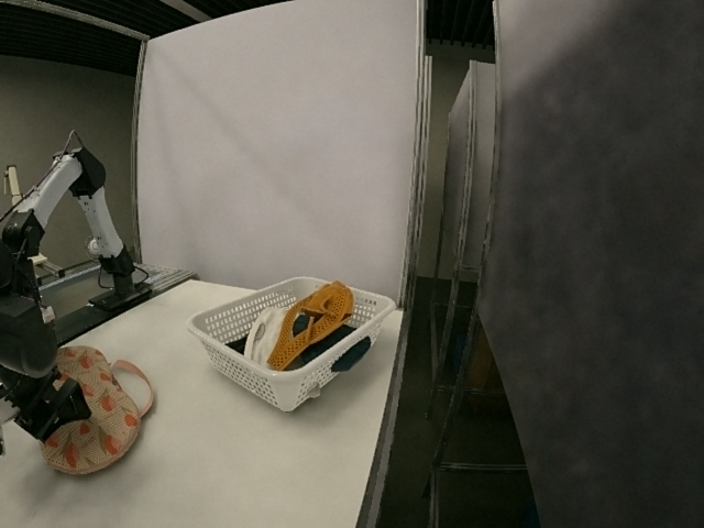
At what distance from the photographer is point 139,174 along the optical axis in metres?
1.029

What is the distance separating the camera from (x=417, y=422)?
1.626 m

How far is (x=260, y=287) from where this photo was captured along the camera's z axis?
1.017 m

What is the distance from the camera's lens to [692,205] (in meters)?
0.133

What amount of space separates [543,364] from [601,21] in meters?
0.451

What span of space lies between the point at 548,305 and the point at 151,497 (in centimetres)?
58.3

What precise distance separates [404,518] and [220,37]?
194.3 cm

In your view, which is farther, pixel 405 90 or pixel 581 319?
pixel 405 90

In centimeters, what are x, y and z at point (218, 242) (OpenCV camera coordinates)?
(-45.1, -7.2, 102.0)

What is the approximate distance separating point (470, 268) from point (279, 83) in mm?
1091

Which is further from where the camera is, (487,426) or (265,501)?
(487,426)

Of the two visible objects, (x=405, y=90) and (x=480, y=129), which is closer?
(x=405, y=90)

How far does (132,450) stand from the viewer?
318 mm

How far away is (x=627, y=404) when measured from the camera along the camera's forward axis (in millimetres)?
184

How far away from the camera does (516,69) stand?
1.842 feet

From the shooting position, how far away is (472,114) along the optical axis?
3.991 feet

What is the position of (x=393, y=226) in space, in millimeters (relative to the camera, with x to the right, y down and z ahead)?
(113, -104, 874)
